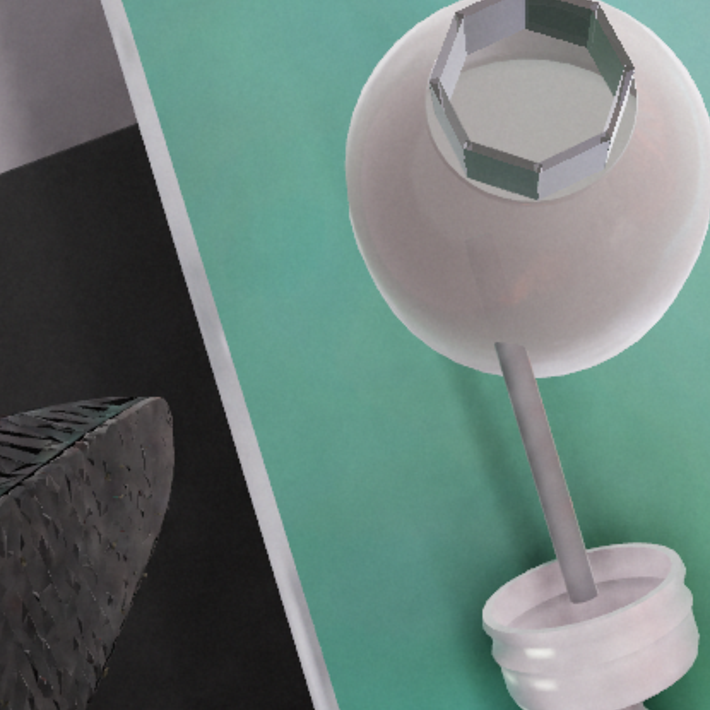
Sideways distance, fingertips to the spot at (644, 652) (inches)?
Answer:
Right 0.7 in
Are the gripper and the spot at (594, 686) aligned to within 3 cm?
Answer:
No
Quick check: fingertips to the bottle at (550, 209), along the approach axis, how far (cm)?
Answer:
About 5.0 cm
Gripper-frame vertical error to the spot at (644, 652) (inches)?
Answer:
Down 2.4 in
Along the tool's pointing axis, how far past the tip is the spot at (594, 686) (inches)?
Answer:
About 1.8 in
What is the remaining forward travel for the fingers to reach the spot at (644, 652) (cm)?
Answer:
About 4.8 cm
